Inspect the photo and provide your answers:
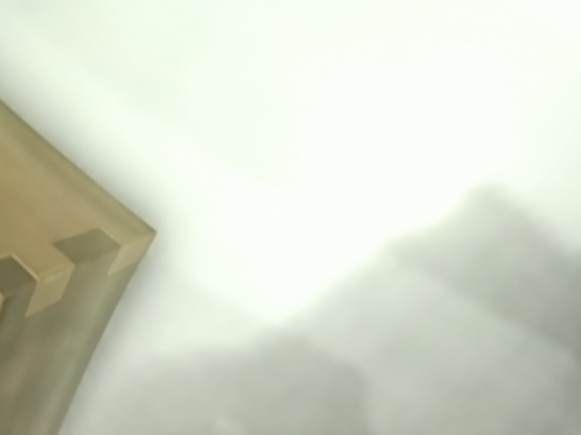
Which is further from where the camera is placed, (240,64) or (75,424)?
(75,424)

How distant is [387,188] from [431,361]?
41 mm

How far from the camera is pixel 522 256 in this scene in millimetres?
95

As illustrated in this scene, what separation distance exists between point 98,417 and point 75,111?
81 mm

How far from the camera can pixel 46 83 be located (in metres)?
0.111

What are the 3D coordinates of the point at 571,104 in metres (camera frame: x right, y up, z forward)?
(0.059, 0.026, 0.089)

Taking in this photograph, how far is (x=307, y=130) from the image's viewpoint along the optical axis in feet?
0.331

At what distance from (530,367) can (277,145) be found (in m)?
0.077

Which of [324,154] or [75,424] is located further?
[75,424]

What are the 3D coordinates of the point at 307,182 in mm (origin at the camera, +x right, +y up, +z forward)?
(4, 7, 102)

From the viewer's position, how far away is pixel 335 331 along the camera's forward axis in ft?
0.345

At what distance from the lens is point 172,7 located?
10.3 cm

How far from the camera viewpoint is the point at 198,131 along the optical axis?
0.105 metres

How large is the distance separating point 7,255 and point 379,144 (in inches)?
2.88

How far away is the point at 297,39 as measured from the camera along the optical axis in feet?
0.324

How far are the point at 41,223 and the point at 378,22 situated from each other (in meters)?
0.077

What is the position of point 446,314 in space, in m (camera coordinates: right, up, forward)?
(0.034, -0.021, 0.100)

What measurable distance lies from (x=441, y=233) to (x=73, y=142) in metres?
0.090

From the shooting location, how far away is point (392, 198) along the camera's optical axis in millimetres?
99

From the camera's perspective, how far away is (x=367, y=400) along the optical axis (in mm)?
106
